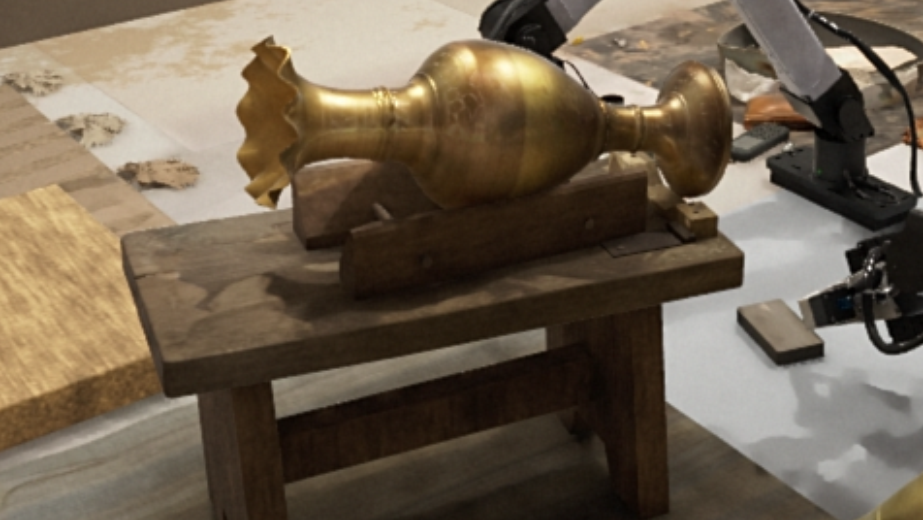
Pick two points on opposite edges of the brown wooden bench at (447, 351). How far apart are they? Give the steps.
Real size: about 45.0 cm
Endpoints: (200, 427), (744, 262)
Size in pixels = sqrt((744 - 200)^2 + (427 - 262)^2) = 568 px
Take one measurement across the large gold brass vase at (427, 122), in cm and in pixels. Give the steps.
Real size: about 39.8 cm
Endpoints: (240, 122), (732, 122)
Size in pixels = 732 - 240 = 492 px
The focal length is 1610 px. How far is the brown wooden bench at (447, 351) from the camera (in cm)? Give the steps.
Depth = focal length * real size / size in pixels = 1610 * 45.0 / 568 = 127.6 cm
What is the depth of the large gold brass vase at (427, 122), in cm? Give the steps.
Depth = focal length * real size / size in pixels = 1610 * 39.8 / 492 = 130.2 cm
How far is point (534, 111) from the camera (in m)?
1.234
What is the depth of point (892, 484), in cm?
139.0
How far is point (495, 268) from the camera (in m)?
1.254
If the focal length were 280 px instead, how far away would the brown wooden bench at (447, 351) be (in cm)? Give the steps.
Depth = focal length * real size / size in pixels = 280 * 45.0 / 568 = 22.2 cm
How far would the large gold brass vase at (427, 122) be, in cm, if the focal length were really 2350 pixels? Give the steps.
Depth = focal length * real size / size in pixels = 2350 * 39.8 / 492 = 190.1 cm
